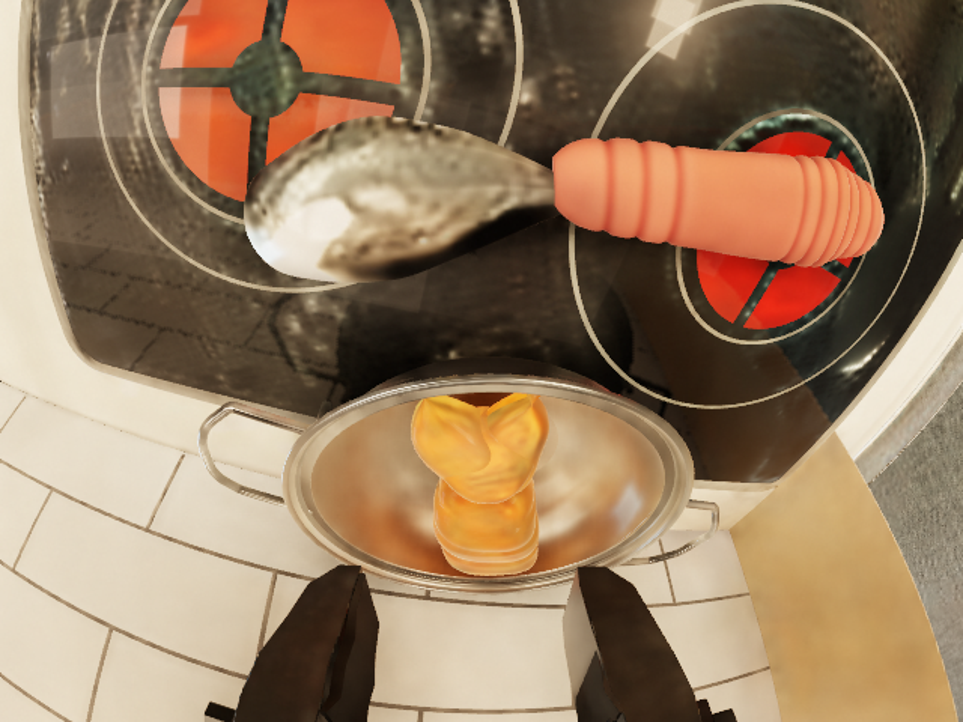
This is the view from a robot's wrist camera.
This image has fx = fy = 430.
How much up-down offset separates the spot at (723, 44) from the TCP's approach line in the tool frame?
Nudge it 11.6cm up.
How much up-down offset separates the orange toy from the TCP's approach line in the tool frame?
Nudge it 0.6cm up.
How much up-down offset separates the spot at (953, 289) from the TCP's approach line in the tool frame?
Nudge it 7.6cm up.
How much up-down offset separates the spot at (230, 194) from the TCP's approach line in the tool frame?
Nudge it 8.8cm up.
The spot at (230, 194), left of the hand or right of it?
I'd say left.
gripper pushed 3cm where it points... still short of the orange toy?
no
Estimate the left/right move needed to align the gripper with the orange toy.
Around 0.1cm to the right.
Left or right of the gripper: the spot at (723, 44)?
Right, that's it.
